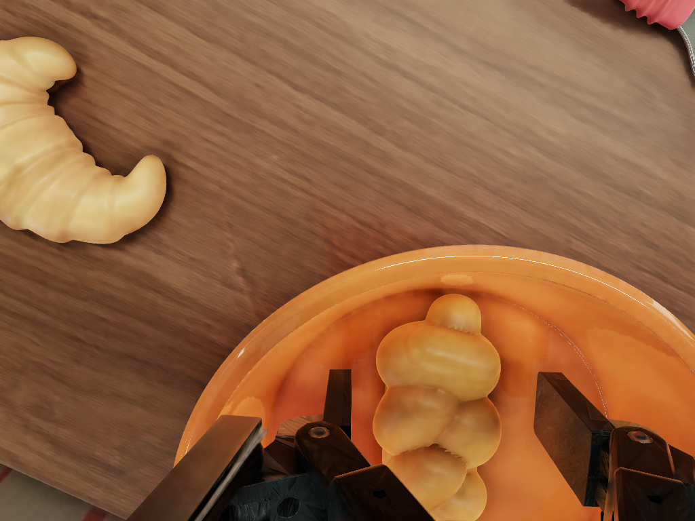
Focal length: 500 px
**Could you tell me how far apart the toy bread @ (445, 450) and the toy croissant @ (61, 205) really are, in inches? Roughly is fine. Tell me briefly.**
Approximately 5 inches.

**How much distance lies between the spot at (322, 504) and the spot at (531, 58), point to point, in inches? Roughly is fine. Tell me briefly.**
Roughly 5 inches in a straight line.

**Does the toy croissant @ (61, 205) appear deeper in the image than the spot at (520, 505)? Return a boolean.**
False

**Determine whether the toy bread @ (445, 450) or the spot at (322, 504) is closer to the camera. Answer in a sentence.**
The spot at (322, 504) sits closer.

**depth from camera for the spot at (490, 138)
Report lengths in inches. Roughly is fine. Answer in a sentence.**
It's 6 inches away.

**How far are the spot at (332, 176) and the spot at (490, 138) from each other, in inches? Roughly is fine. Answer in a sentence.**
They're about 2 inches apart.

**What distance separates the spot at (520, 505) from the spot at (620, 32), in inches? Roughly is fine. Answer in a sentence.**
I'd say 6 inches.

